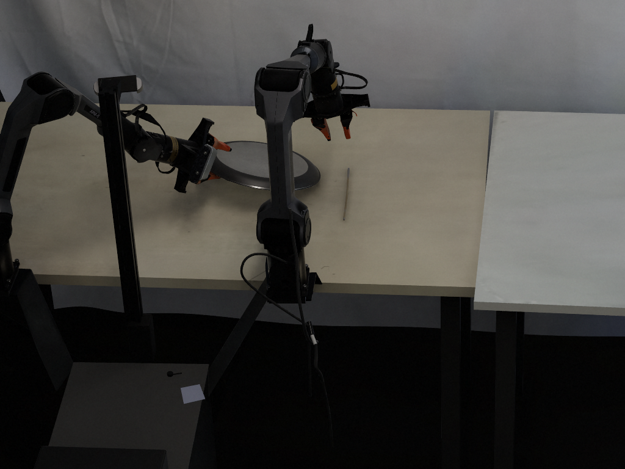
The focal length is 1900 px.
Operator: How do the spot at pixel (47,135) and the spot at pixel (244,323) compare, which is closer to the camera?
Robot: The spot at pixel (244,323)
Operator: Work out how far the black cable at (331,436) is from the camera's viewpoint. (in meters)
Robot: 3.7 m
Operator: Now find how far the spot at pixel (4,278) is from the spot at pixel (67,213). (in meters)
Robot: 0.3 m
